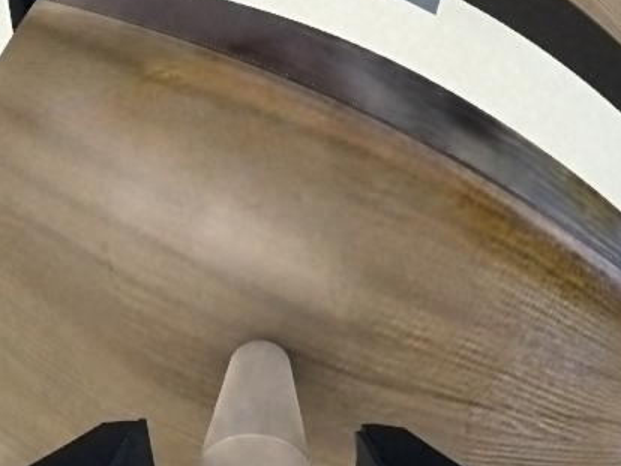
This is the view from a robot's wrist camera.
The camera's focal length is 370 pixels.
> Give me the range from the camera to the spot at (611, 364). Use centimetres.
It's 19.5 cm away.
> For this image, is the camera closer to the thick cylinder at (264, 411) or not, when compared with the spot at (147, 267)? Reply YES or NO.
YES.
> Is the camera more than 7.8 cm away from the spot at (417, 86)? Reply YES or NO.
YES.
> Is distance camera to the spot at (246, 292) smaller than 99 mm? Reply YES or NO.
NO.
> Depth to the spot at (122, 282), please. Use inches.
Looks like 6.2 in.
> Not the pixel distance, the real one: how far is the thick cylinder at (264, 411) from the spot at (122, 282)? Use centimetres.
It's about 10.6 cm.
